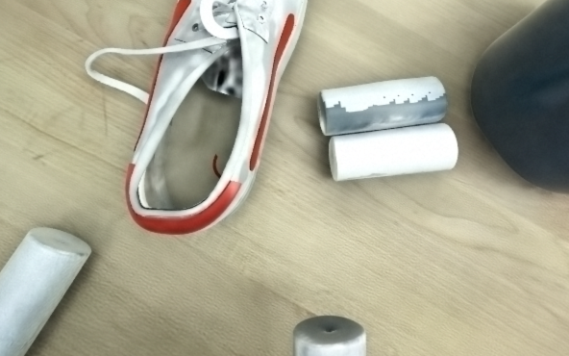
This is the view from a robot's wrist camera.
Is the distance from the camera to the roll seen at (327, 347) smaller than the distance from the camera to the surface at (348, 300)? Return a boolean. True
the surface at (443, 184) or the surface at (353, 344) nearer to camera The surface at (353, 344)
Which one's nearer, the surface at (319, 164) or the white red shoe seen at (213, 54)? The white red shoe seen at (213, 54)
What's the camera's distance to the surface at (406, 221)? Use inches. 8.6 inches
What's the distance between the surface at (390, 190) and the white red shoe seen at (213, 54)? Use inches. 5.7 inches
